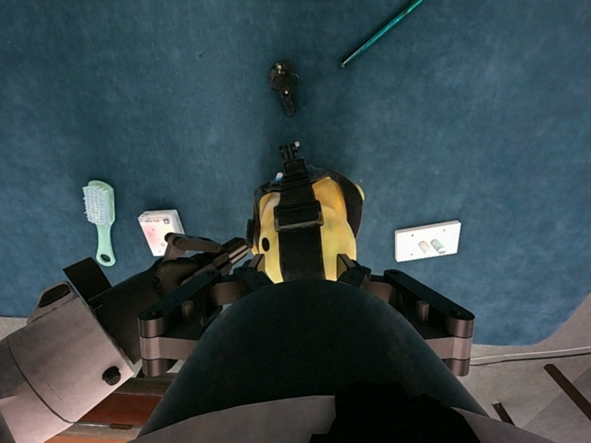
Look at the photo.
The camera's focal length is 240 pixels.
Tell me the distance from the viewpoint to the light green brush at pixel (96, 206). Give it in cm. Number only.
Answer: 36.3
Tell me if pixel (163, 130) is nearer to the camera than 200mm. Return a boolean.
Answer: False
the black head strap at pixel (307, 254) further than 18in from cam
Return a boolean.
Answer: False
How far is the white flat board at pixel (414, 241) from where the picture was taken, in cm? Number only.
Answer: 39.8
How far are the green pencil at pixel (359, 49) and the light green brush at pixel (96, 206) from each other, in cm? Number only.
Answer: 42.4
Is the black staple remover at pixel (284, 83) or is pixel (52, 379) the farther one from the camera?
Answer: black staple remover at pixel (284, 83)
